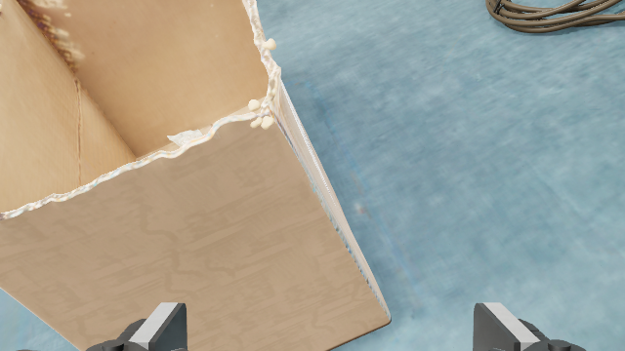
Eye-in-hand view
Operator: Which is at less depth: pixel (174, 75) or pixel (26, 200)? Tell me briefly.
Robot: It's pixel (26, 200).
Operator: Which is at less depth: pixel (72, 79) or pixel (277, 223)? Tell me briefly.
Robot: It's pixel (277, 223).
Operator: Estimate the distance between the camera and pixel (227, 313). Tell me briefly.
Robot: Roughly 277 millimetres.
Operator: For this image, determine the depth of pixel (311, 318). Tell me briefly.
Robot: Roughly 294 millimetres.
Operator: Measure the straight-line distance from pixel (26, 200) to pixel (197, 332). Tell me briefly.
Robot: Best guess: 98 millimetres.
Operator: How much distance separates the camera from pixel (197, 332)? Tell me briefly.
Robot: Close to 281 millimetres.
